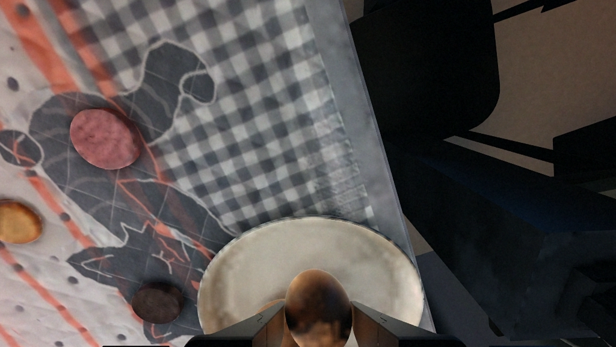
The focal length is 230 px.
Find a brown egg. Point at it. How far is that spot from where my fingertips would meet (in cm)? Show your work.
Where the fingertips would meet: pixel (319, 305), depth ≈ 16.6 cm
Brown egg: pixel (322, 319), depth ≈ 13.5 cm
Forward = object depth - fingertip depth = 13.5 - 16.6 = -3.1 cm
Right of the fingertips ≈ 0.0 cm
Down from the fingertips ≈ -1.0 cm
Distance = √(forward² + right² + down²) = √((-3.1)² + 0.0² + (-1.0)²) = 3.3 cm
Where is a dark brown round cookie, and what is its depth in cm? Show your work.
Location: (150, 297)
Edge pixels: (136, 291), (180, 314)
Apparent span = √((180 - 136)² + (314 - 291)²) = 50 px
True span ≈ 4.5 cm
Distance = focal length · true span / apparent span = 230 · 4.5 / 50 = 20.7 cm
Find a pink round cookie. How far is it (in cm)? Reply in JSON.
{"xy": [106, 132], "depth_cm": 16.7}
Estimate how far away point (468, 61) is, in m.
0.672
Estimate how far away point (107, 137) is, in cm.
16.9
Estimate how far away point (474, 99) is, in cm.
70.8
